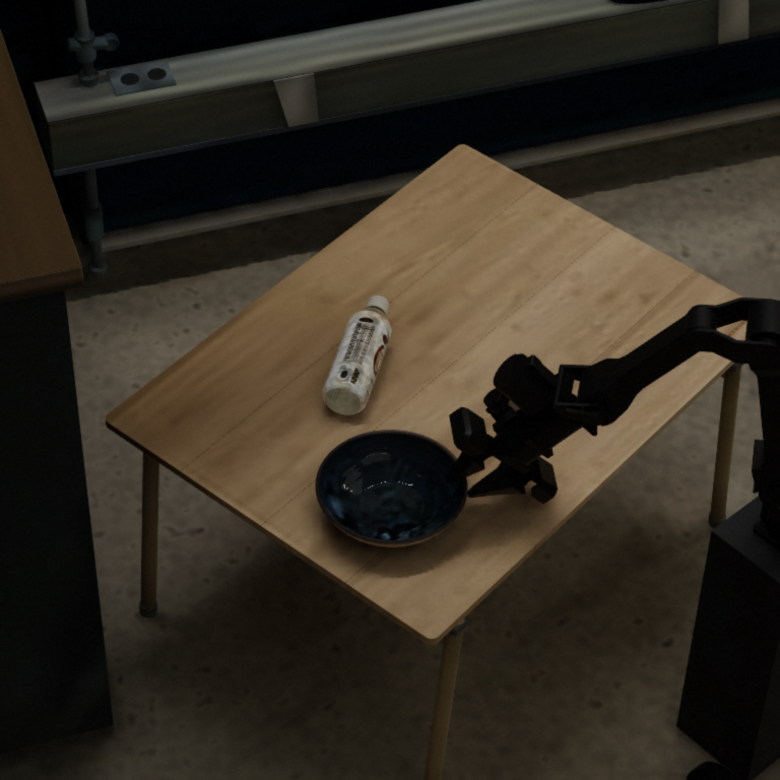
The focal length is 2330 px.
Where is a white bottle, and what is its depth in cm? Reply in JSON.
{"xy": [360, 345], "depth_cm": 330.3}
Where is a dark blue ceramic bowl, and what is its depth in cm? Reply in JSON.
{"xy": [389, 504], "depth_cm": 317.1}
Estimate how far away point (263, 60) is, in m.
3.905
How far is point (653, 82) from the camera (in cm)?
433.8
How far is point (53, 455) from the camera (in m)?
3.019
